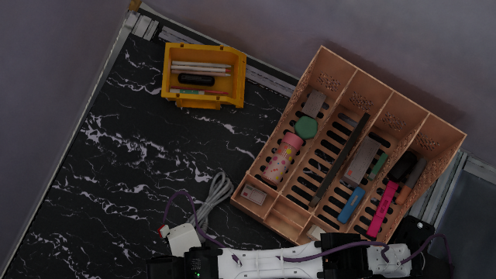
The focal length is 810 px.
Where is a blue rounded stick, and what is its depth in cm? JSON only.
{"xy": [349, 209], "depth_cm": 175.6}
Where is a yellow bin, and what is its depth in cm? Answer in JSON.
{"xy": [223, 53], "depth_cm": 177.5}
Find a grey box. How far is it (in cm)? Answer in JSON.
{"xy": [355, 177], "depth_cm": 174.2}
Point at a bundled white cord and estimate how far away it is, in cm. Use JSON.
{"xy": [220, 184], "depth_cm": 174.6}
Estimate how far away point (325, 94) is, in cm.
182.6
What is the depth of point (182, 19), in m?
1.882
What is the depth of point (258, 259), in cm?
135.3
